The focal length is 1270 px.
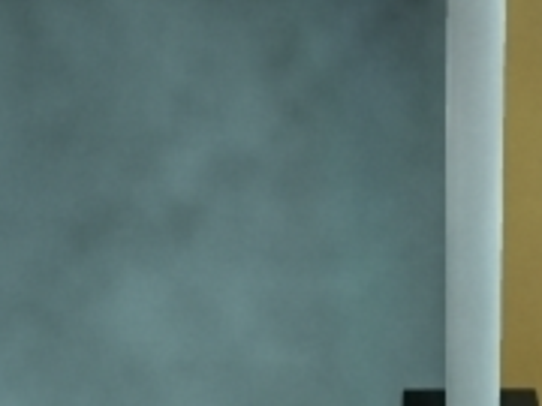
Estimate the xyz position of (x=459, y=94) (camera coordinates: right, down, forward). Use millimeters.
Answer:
(17, -10, 114)

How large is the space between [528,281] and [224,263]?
0.849 feet

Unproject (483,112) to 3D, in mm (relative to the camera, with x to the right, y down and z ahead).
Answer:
(19, -8, 114)

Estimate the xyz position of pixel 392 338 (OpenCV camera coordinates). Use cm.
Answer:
(2.7, 3.0, 28.4)

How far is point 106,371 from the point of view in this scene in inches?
11.79

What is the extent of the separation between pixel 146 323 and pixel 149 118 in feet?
0.15

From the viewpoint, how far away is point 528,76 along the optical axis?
496 mm

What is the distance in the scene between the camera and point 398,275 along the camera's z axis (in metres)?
0.28

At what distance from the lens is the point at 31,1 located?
0.28 m

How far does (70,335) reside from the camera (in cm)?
29.9

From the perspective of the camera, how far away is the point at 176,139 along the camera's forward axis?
0.28m

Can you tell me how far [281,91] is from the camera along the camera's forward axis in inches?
10.89

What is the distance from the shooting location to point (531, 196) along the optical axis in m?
0.51

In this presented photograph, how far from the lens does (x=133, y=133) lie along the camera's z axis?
285 mm
